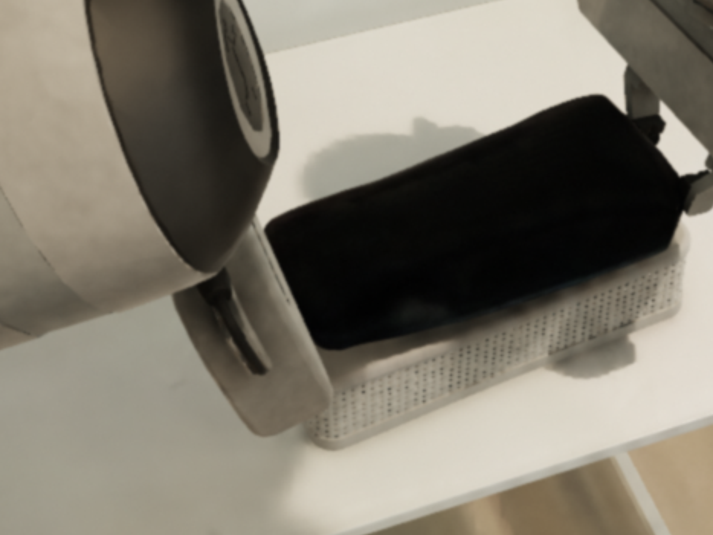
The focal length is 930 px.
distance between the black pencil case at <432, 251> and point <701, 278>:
0.216 metres
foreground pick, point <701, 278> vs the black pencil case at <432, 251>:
the black pencil case at <432, 251>
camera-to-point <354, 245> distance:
0.465 metres
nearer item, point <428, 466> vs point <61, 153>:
point <61, 153>
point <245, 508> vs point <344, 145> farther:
point <344, 145>
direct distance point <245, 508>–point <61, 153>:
0.344 metres
